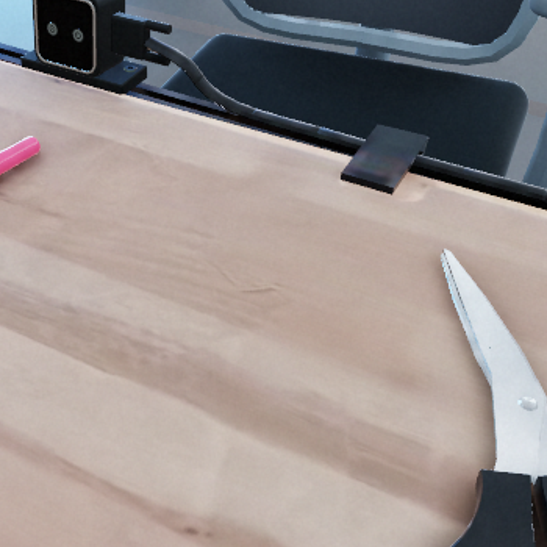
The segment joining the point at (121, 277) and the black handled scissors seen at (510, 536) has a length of 0.179 meters.
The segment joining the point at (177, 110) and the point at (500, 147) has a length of 0.719 meters.
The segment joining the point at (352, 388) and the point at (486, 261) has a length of 0.099 meters.
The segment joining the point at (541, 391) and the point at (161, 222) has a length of 0.174 meters.
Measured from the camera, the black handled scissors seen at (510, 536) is 0.258 meters away.
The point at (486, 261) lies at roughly 0.372 meters from the camera.
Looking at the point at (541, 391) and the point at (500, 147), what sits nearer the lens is the point at (541, 391).
